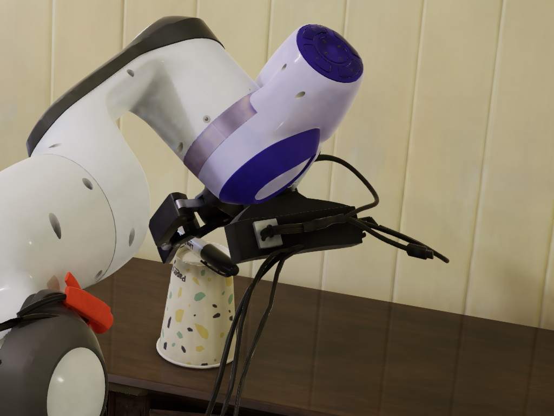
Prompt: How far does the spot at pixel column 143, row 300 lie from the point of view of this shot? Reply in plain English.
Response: The depth is 2.05 m.

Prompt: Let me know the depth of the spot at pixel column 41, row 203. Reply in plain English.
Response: Somewhere near 1.37 m.

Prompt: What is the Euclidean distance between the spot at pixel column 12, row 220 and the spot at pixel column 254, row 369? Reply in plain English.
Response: Around 0.63 m, point to point.

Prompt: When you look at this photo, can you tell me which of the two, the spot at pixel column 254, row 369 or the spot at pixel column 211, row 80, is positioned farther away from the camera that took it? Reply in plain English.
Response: The spot at pixel column 254, row 369 lies farther out.

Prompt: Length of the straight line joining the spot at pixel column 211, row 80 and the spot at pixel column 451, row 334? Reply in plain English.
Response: I'd say 0.54 m.

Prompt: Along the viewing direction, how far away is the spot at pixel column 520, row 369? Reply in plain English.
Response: Looks like 1.97 m.

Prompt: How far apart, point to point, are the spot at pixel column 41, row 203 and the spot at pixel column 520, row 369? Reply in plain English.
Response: Approximately 0.76 m.

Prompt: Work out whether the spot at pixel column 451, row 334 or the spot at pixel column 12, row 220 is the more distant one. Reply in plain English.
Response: That's the spot at pixel column 451, row 334.

